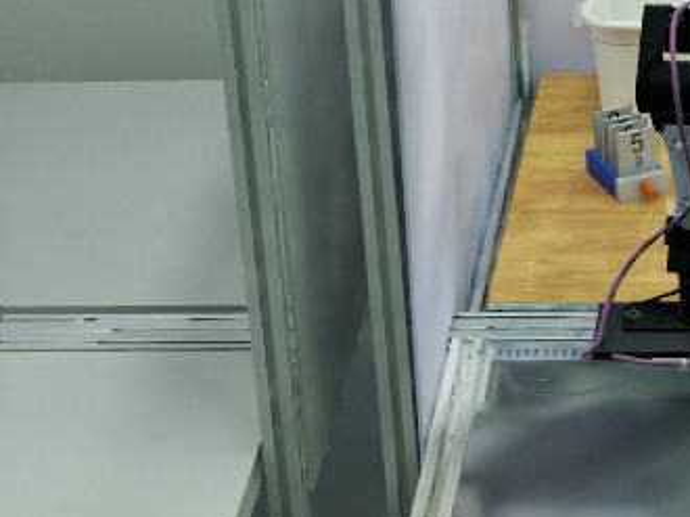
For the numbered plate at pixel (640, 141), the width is 0.2 ft.
